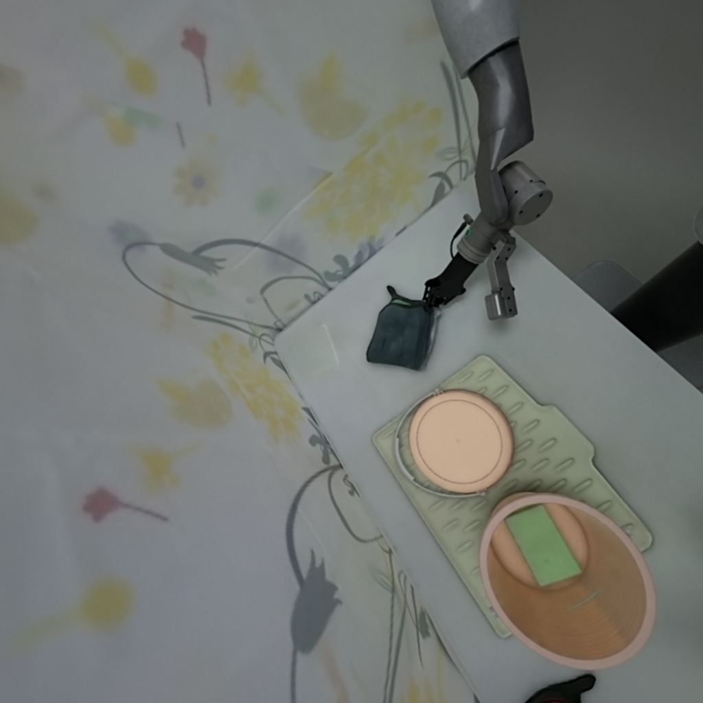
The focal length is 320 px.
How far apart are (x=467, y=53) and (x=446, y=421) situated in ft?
1.606

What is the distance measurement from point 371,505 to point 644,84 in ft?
6.857

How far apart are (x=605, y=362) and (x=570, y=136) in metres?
1.434

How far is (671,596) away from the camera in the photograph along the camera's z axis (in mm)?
481

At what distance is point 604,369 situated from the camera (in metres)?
0.575

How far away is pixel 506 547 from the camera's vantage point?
0.554 m

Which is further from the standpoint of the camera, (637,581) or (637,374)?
(637,374)

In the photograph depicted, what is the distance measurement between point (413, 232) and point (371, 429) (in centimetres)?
47.7

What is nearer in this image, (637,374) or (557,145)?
(637,374)

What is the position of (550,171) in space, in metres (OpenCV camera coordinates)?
(0.906, -0.818, 1.437)

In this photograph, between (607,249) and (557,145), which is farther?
(557,145)

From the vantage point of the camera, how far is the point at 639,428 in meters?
0.540

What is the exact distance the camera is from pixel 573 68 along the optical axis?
1.515m

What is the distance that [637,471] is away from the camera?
52.7 centimetres

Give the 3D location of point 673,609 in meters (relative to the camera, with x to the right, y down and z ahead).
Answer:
(0.488, 0.391, 0.477)

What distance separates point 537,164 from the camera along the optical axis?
1463mm

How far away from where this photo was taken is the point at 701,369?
911 millimetres
